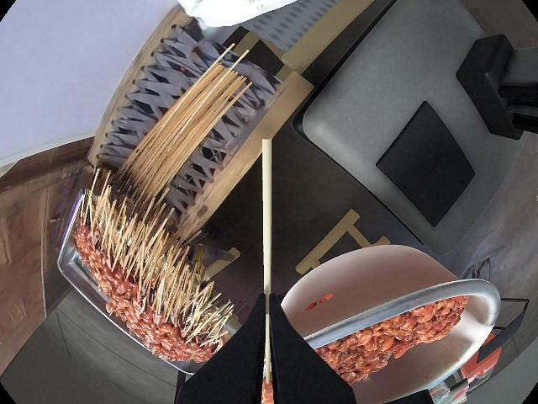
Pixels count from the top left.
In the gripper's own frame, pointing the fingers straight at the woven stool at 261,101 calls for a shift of 0.9 cm to the left and 11.4 cm up.
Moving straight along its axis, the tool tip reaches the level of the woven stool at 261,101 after 20.3 cm.
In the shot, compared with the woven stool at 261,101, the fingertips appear lower.
